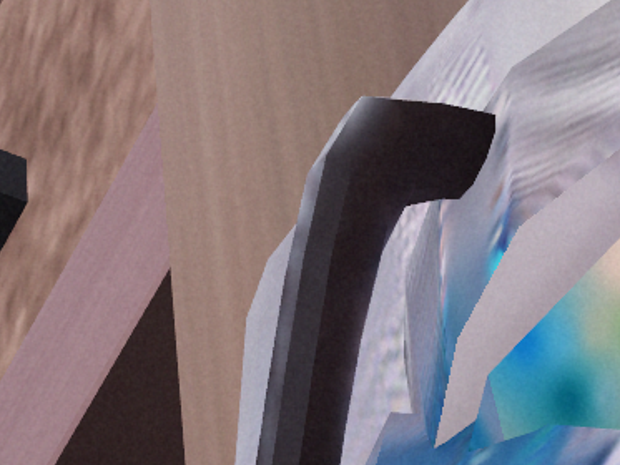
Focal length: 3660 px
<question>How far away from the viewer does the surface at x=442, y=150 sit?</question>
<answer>About 340 mm</answer>
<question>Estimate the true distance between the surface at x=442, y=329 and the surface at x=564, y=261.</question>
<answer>About 17 mm</answer>
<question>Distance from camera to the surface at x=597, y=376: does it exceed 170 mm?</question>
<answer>Yes</answer>
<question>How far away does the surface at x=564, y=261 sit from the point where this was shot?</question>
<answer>About 334 mm</answer>
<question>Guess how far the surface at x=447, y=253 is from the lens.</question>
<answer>About 346 mm</answer>
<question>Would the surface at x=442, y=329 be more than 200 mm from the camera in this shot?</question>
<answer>Yes</answer>
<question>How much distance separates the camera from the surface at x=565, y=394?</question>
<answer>About 327 mm</answer>
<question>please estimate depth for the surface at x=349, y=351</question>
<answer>About 313 mm</answer>
